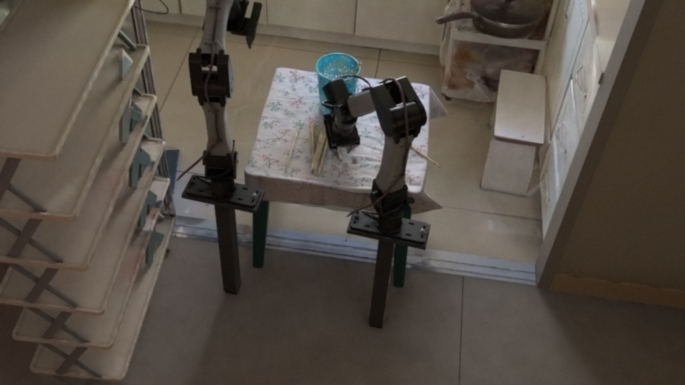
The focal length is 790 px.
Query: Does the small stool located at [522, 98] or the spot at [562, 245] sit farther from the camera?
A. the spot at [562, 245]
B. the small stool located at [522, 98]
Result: B
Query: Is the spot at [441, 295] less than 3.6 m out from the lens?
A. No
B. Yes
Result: B
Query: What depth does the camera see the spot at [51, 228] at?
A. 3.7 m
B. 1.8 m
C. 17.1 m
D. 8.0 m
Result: B
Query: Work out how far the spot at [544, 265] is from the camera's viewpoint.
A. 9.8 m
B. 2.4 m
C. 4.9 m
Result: B
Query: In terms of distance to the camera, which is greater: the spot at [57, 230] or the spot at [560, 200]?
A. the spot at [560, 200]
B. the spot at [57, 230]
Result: A
